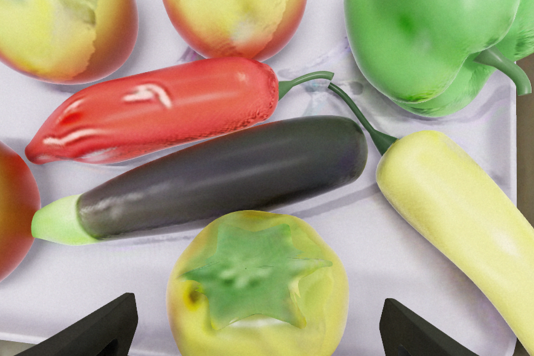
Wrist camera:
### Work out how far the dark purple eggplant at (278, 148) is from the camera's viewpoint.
approximately 0.123m

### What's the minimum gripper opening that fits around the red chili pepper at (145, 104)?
approximately 0.036m

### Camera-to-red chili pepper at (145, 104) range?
approximately 0.131m

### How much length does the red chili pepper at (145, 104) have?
approximately 0.123m

